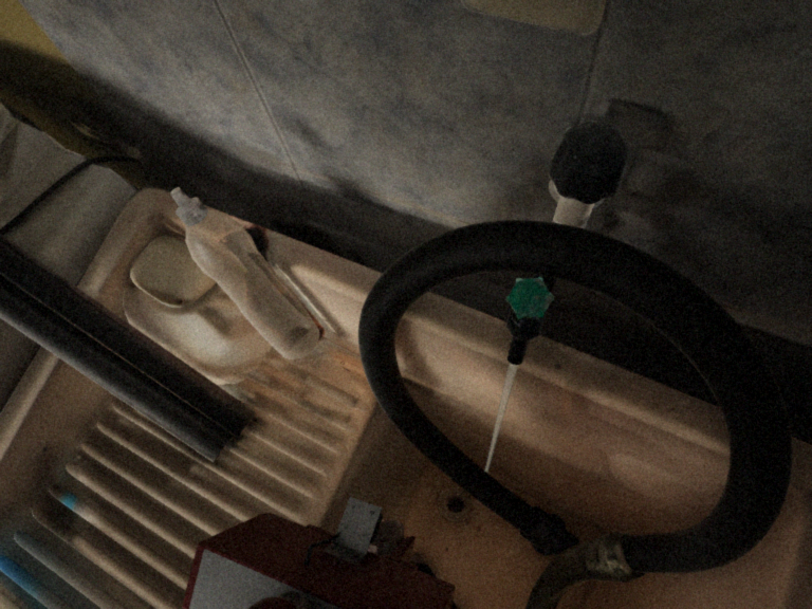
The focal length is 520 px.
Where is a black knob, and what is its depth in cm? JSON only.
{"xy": [594, 144], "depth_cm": 30.7}
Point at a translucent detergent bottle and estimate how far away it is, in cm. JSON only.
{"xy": [285, 326], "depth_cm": 56.4}
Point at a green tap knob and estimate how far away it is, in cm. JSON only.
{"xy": [523, 294], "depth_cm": 31.4}
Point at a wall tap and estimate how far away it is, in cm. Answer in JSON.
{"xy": [521, 338], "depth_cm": 35.5}
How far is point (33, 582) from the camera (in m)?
0.519
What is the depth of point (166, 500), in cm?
54.7
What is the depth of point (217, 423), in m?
0.587
